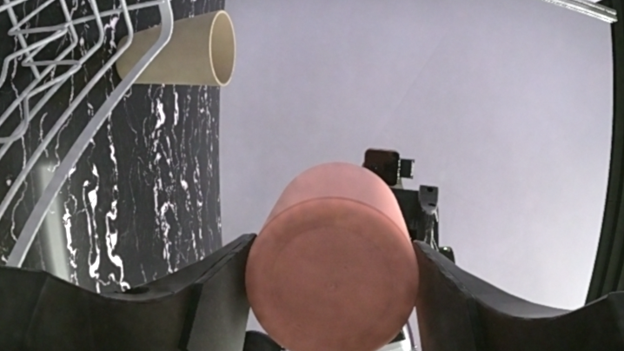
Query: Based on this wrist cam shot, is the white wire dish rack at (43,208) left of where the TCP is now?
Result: yes
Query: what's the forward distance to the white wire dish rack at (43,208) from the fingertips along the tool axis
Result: 5 millimetres
